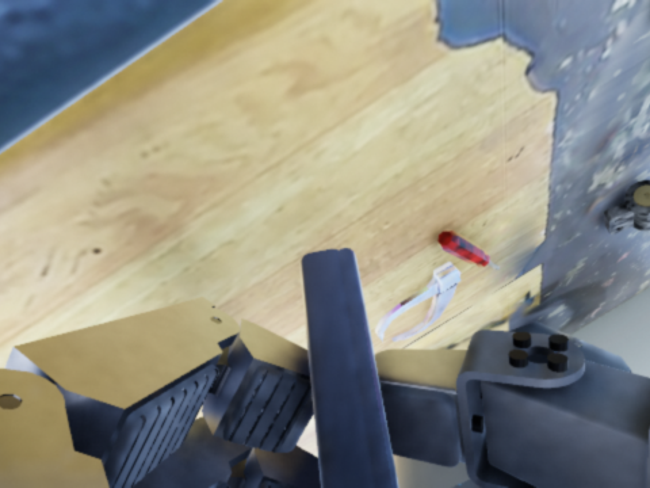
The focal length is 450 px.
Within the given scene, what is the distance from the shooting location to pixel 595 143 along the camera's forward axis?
0.774ft

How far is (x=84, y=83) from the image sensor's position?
66 mm

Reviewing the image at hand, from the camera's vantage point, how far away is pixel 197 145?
13.9 cm

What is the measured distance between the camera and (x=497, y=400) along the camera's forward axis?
9.7cm

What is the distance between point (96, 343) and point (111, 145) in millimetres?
69

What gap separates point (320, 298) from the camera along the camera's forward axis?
0.105 m

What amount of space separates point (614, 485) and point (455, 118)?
134 mm

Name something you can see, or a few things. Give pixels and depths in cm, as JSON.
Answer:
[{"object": "silver caliper", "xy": [444, 278], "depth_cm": 25.9}, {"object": "small metal mechanism", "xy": [639, 204], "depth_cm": 28.2}]

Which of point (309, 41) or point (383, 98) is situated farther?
point (383, 98)

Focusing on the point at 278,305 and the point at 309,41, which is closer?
the point at 309,41

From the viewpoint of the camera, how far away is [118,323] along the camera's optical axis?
8.8 centimetres

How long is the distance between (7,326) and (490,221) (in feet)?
0.742

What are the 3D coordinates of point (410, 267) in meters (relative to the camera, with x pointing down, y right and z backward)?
(0.013, 0.047, -0.248)

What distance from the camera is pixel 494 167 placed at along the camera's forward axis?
0.214 metres

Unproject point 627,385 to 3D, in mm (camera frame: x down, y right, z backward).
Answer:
(27, 58, -88)

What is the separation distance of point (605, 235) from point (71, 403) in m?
0.364

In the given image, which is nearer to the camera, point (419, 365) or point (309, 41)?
point (419, 365)

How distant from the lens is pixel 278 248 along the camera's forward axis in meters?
0.190
